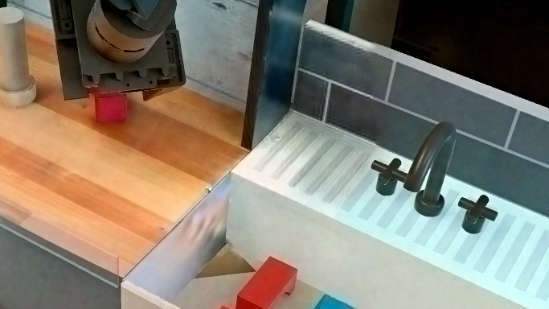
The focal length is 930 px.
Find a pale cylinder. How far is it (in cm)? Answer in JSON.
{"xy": [18, 67], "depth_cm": 86.8}
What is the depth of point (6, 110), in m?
0.885
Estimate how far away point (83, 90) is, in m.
0.798
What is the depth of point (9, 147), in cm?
84.6
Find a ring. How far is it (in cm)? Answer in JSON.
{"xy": [10, 101], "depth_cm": 88.5}
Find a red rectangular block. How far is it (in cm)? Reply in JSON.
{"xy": [271, 282], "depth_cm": 83.4}
